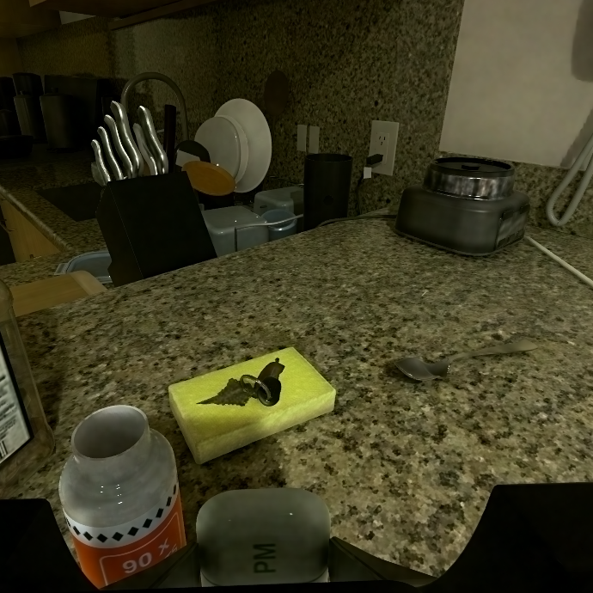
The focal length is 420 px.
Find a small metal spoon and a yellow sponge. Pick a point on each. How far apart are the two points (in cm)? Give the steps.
Small metal spoon: at (433, 370), depth ≈ 37.9 cm
Yellow sponge: at (247, 426), depth ≈ 29.9 cm
Gap in the image plane ≈ 16.4 cm
Depth gap = 37.9 − 29.9 = 8.0 cm
Straight-line distance = √(gap in the image plane² + depth gap²) = √(16.4² + 8.0²) = 18.2 cm
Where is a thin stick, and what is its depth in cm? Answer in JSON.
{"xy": [537, 246], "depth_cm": 65.5}
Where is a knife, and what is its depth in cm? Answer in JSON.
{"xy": [119, 143], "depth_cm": 64.9}
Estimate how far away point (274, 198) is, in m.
0.944
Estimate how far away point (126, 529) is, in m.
0.175
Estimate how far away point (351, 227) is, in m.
0.744
